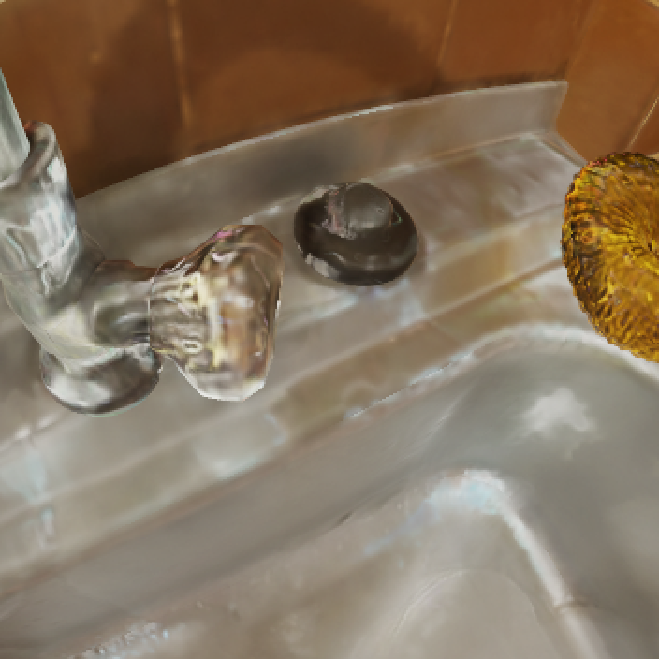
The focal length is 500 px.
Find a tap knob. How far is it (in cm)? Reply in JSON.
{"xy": [234, 302], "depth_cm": 9.8}
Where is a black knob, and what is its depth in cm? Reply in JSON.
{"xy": [364, 229], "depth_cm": 15.9}
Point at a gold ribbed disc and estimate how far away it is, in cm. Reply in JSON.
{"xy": [628, 261], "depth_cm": 14.9}
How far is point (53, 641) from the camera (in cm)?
22.0
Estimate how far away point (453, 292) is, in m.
0.180
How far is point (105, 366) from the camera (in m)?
0.136
